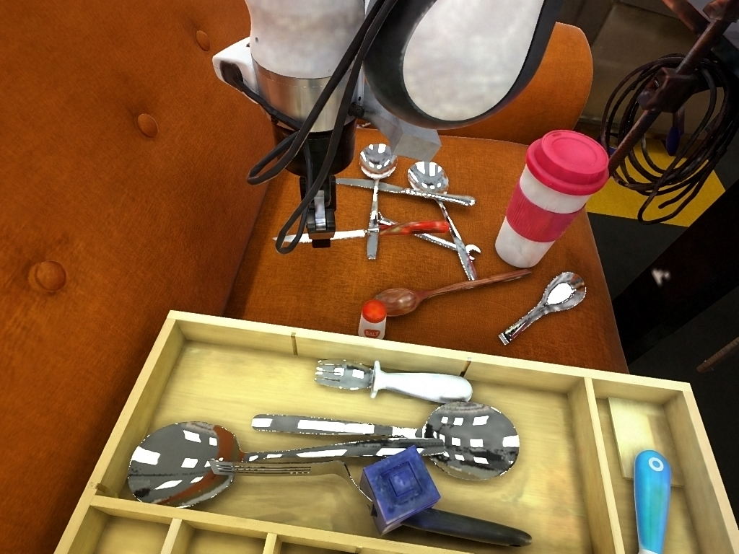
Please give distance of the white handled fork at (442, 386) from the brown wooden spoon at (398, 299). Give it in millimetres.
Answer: It's about 216 mm.
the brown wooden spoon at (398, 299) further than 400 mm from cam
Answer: yep
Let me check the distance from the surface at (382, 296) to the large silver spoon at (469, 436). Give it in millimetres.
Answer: Looks like 248 mm.
